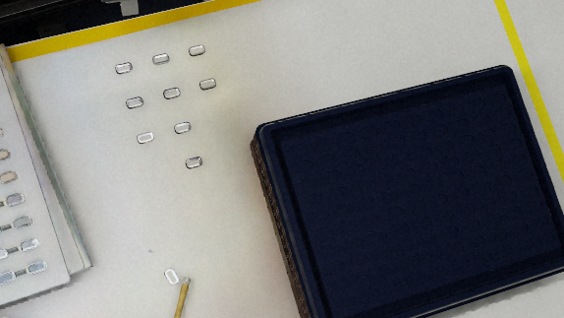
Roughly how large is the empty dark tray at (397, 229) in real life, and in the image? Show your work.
True size ≈ 25.6 cm
Opposite edges: (286, 239), (542, 154)
Apparent size = sqrt((542 - 286)^2 + (239 - 154)^2) = 270 px
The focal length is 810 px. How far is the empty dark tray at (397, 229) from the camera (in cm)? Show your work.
Depth = focal length * true size / apparent size = 810 * 25.6 / 270 = 76.8 cm
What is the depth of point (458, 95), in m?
0.765
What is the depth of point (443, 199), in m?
0.736
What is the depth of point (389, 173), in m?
0.728
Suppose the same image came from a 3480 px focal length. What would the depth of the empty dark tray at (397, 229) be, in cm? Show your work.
Depth = focal length * true size / apparent size = 3480 * 25.6 / 270 = 330.0 cm
